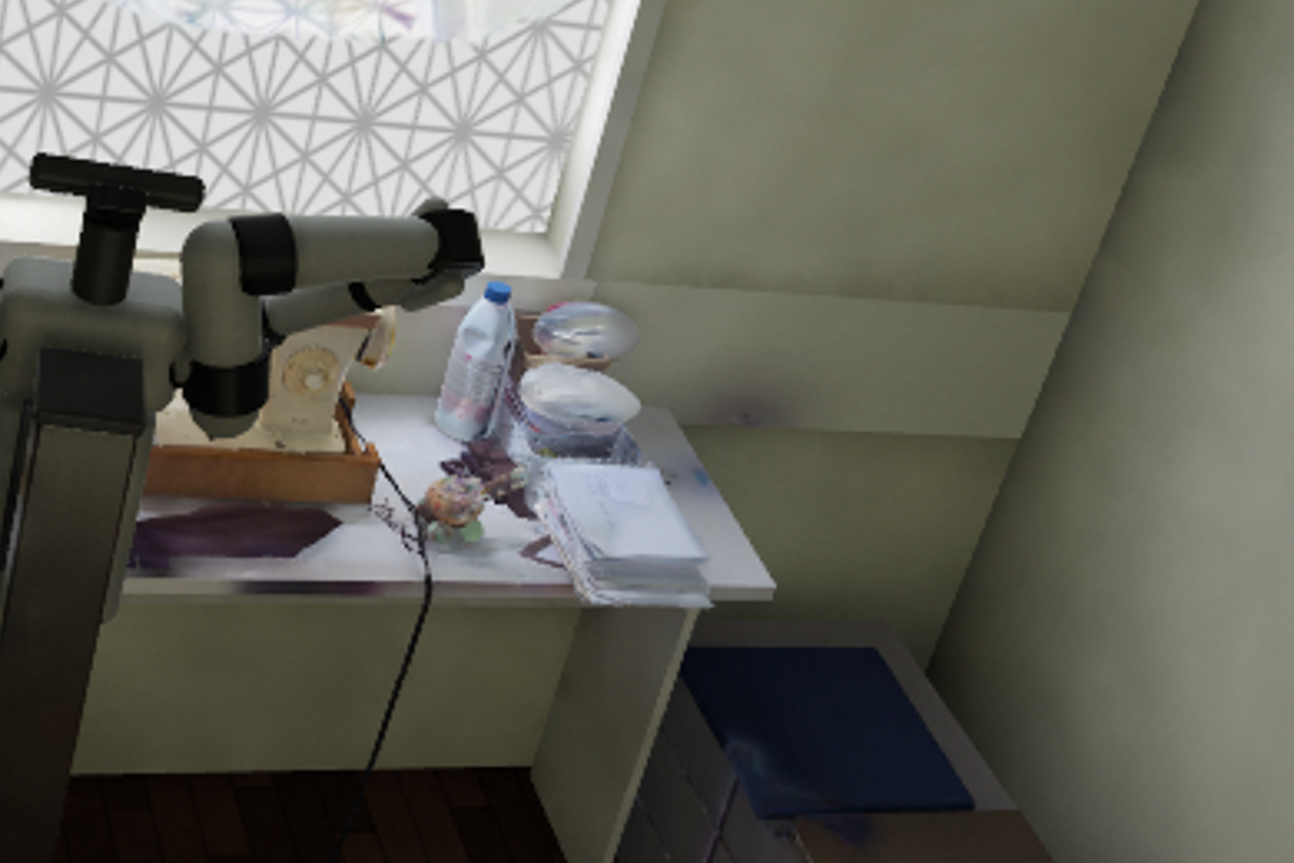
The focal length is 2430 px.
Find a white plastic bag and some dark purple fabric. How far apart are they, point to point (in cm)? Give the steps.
White plastic bag: pixel (588, 403), depth: about 342.5 cm
Dark purple fabric: pixel (277, 526), depth: about 318.4 cm
Difference in the image plane: about 43.6 cm
Depth difference = 342.5 - 318.4 = 24.1 cm
Total distance = sqrt(difference in the image plane^2 + depth difference^2) = sqrt(43.6^2 + 24.1^2) = 49.8 cm
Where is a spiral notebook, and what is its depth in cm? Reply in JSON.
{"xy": [628, 502], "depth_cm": 336.4}
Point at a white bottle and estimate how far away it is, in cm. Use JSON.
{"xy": [482, 330], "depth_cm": 343.4}
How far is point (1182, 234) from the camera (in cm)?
367.0
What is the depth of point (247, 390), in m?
2.610
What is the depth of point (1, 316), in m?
2.539
